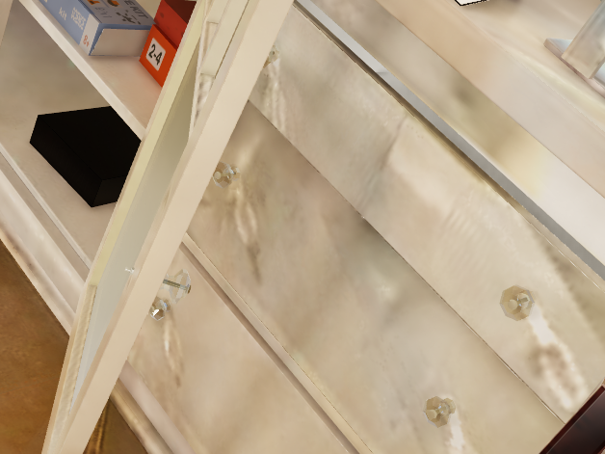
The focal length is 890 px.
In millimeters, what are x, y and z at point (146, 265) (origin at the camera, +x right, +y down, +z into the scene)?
(-152, 38, 869)

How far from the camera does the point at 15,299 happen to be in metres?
1.597

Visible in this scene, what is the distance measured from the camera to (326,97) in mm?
1095

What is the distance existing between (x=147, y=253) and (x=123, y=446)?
694 millimetres

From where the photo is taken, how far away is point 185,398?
1393 millimetres

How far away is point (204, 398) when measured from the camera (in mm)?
1362

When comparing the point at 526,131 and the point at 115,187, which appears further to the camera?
the point at 115,187

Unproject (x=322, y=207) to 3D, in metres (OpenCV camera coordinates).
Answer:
(0.026, -0.025, 1.168)

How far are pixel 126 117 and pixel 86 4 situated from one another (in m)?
0.227

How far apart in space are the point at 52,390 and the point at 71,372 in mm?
223

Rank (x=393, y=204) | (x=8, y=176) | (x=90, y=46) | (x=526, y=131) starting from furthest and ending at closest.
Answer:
1. (x=8, y=176)
2. (x=90, y=46)
3. (x=393, y=204)
4. (x=526, y=131)

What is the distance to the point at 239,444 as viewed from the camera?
4.338 ft

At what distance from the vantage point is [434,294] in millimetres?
1068

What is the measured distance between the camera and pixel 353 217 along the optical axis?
1.136m

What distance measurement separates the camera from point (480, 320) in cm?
99.1

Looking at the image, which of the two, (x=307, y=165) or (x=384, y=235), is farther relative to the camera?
(x=307, y=165)

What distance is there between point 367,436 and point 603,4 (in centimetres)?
59.5
